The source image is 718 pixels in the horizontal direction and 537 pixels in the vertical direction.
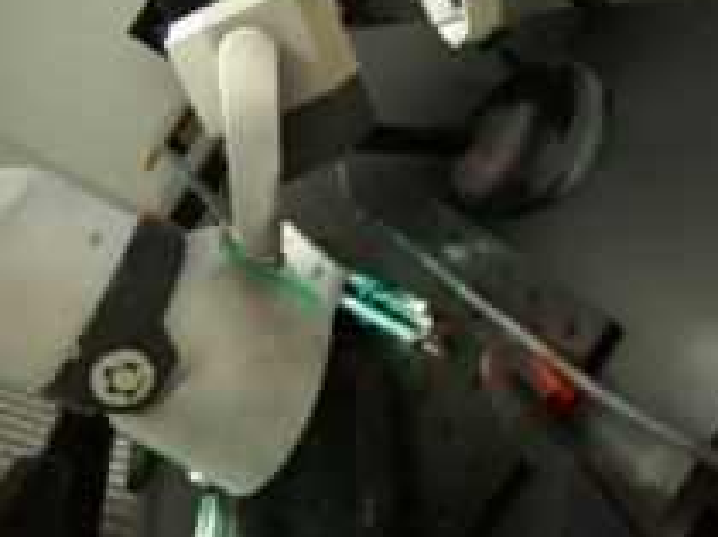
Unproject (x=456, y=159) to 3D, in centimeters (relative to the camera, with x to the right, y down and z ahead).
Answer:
(6.6, -8.7, 37.1)

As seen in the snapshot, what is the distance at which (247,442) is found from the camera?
334mm

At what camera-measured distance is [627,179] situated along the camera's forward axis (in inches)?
10.58

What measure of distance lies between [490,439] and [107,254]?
0.216m

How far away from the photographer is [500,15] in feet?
0.873

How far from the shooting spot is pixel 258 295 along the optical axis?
334 millimetres

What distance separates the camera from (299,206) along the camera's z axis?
1.860 feet

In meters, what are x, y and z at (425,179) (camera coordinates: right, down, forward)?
(0.048, -0.080, 0.410)

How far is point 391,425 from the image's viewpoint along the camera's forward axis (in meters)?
0.314

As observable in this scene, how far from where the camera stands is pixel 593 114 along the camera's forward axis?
0.288 m

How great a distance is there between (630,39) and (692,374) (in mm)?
188

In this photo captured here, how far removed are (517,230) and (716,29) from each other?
0.144m

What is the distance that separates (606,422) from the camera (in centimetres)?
24.4

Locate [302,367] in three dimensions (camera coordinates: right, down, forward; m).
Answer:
(-0.040, 0.049, 0.339)

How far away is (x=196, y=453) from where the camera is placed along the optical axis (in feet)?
1.123

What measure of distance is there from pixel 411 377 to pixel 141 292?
0.526 ft
